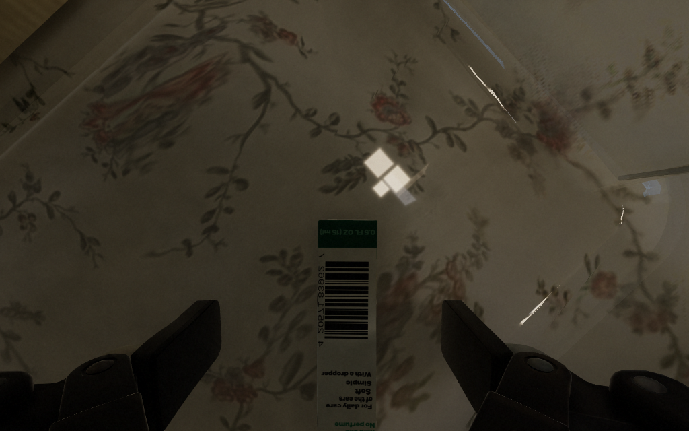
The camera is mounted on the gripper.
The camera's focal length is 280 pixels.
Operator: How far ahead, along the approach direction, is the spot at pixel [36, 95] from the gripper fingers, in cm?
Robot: Approximately 4.8 cm
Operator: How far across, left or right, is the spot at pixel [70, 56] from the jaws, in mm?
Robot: Left 148 mm
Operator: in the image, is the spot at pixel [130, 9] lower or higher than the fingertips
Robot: Higher
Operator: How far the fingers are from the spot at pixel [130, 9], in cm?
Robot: Approximately 19.6 cm
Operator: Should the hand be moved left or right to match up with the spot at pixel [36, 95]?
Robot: Left
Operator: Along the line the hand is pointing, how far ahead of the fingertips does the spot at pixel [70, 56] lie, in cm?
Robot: Approximately 5.0 cm
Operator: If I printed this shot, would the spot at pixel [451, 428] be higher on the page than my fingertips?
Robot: No
